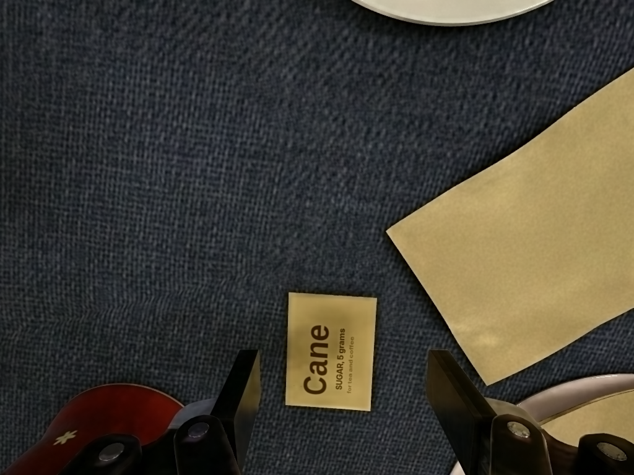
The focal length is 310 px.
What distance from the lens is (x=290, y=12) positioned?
0.14 m

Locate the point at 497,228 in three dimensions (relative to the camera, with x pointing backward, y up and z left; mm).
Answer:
(-156, 4, -90)

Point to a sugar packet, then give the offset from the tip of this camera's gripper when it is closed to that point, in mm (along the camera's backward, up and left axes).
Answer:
(347, 346), offset (-34, -5, -5)

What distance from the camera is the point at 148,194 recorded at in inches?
6.09

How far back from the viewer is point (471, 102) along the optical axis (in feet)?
0.48

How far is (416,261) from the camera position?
157mm

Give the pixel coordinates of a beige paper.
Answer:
(518, 258)

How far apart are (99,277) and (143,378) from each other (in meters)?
0.06

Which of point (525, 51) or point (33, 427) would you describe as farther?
point (33, 427)

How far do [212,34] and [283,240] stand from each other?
99 millimetres

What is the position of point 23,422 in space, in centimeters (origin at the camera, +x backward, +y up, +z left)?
(-18.1, -10.6, 16.9)

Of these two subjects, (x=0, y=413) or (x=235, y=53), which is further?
(x=0, y=413)

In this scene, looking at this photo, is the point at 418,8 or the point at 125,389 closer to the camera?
the point at 418,8

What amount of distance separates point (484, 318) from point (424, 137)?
0.325 feet

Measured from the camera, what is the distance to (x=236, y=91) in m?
0.14

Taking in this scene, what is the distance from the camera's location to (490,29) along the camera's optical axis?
141 millimetres

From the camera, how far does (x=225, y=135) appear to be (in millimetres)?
149

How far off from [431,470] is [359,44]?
23.8 centimetres

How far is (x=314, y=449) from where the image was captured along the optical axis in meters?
0.19
